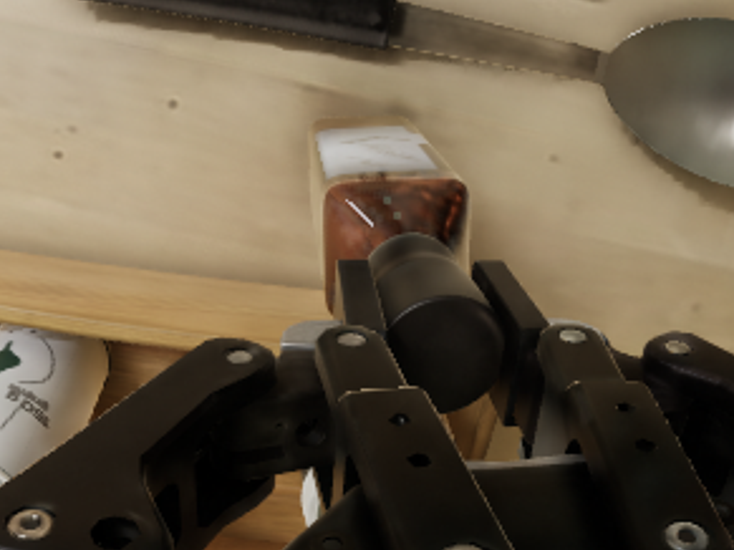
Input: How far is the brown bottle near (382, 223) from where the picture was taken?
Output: 7.1in
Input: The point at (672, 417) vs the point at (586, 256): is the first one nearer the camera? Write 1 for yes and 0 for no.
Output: 1
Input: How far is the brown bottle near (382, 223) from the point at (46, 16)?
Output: 6.4in
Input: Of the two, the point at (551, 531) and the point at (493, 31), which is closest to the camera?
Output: The point at (551, 531)
